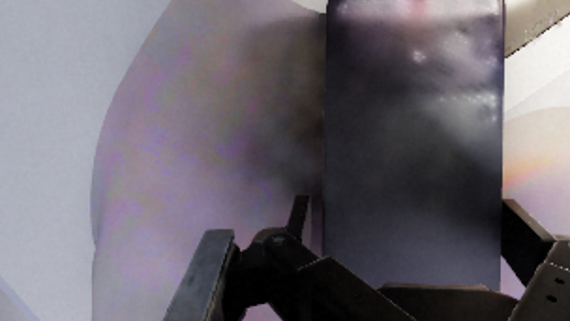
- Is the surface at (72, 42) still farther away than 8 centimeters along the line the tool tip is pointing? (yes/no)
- No.
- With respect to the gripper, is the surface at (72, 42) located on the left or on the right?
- That's left.
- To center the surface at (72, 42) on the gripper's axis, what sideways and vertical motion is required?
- Go 17.5 centimeters to the left and 7.4 centimeters up.
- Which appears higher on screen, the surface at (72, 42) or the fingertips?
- The surface at (72, 42) is higher in the image.
